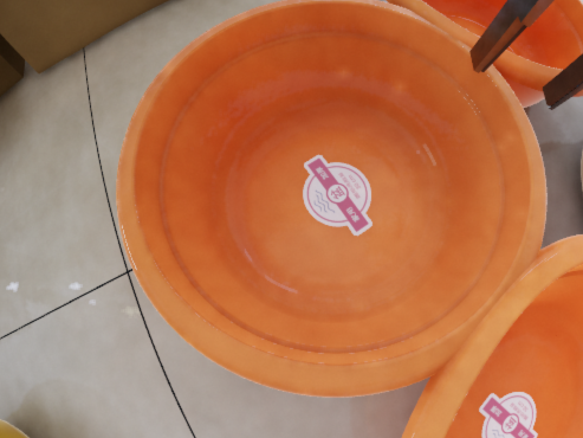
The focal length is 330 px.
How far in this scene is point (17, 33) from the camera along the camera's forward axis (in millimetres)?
329

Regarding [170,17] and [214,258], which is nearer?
[214,258]

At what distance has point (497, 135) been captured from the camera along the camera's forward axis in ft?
0.701

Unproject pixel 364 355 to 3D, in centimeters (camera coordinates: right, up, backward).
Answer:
(4.1, -7.6, -17.1)

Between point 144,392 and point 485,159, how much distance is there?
0.364 meters

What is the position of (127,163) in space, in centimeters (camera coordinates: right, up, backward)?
(-11.0, 3.6, -20.0)

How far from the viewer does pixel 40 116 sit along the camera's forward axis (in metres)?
0.386

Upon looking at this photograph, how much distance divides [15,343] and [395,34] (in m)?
0.532

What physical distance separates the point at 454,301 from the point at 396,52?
8.26 inches

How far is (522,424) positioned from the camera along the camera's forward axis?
220 mm

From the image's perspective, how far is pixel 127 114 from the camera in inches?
14.35

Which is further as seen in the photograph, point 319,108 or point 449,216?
point 319,108

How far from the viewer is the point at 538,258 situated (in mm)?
161

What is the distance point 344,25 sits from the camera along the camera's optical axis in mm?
253

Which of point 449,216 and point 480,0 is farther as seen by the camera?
point 480,0

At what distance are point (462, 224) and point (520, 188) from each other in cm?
6.8

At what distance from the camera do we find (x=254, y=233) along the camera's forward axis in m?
0.301

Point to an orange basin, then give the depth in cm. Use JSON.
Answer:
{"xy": [293, 231], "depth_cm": 29.9}
